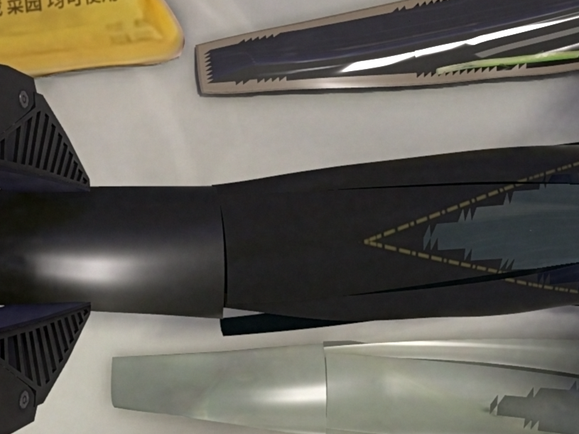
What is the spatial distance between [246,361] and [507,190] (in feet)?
0.601

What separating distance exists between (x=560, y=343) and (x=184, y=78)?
0.299 metres

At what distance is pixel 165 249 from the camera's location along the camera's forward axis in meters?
0.215

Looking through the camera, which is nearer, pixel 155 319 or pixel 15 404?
pixel 15 404

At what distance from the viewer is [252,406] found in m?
0.345

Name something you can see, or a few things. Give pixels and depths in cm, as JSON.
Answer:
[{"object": "dark bouquet sleeve", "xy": [386, 38], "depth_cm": 36.8}]

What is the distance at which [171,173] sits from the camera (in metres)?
0.364

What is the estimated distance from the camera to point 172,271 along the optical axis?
0.705 ft

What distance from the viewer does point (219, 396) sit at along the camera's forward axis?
344mm

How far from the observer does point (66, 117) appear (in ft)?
1.173

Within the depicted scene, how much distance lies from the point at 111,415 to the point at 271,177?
0.206 m

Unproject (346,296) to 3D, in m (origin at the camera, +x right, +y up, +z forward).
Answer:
(0.026, -0.036, 0.260)

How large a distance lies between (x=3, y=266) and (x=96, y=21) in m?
0.208

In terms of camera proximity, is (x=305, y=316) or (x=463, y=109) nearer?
(x=305, y=316)

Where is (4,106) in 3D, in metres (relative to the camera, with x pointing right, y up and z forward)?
(-0.075, 0.029, 0.144)

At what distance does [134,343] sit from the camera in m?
0.356

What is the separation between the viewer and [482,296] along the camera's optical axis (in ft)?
0.993

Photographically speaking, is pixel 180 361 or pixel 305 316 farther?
pixel 180 361
